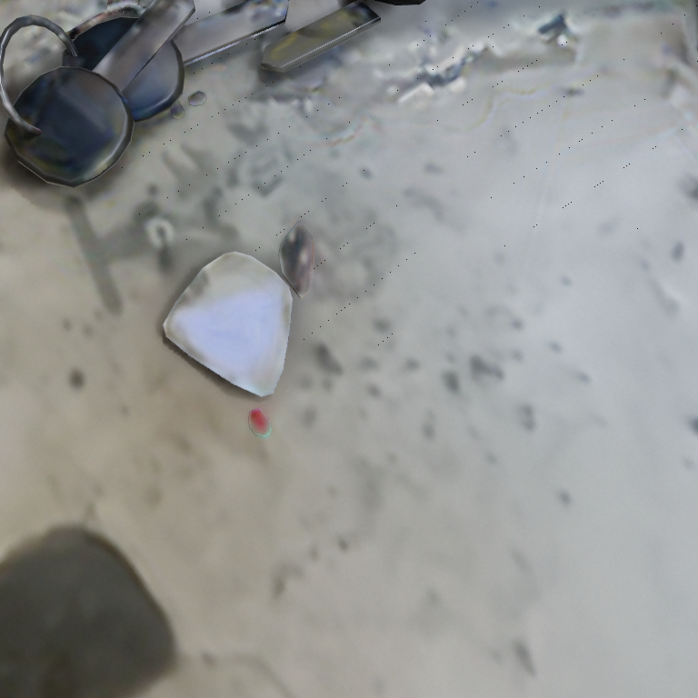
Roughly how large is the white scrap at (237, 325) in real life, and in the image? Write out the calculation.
Actual size: about 2.3 cm
Opposite edges: (210, 369), (273, 269)
Apparent size = sqrt((273 - 210)^2 + (369 - 269)^2) = 118 px
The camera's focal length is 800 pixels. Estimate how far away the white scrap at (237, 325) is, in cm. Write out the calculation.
Distance = focal length * actual size / apparent size = 800 * 2.3 / 118 = 15.6 cm
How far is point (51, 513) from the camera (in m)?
0.147
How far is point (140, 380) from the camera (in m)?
0.153
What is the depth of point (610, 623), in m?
0.155
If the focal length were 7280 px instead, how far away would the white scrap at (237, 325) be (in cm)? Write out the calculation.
Distance = focal length * actual size / apparent size = 7280 * 2.3 / 118 = 141.9 cm
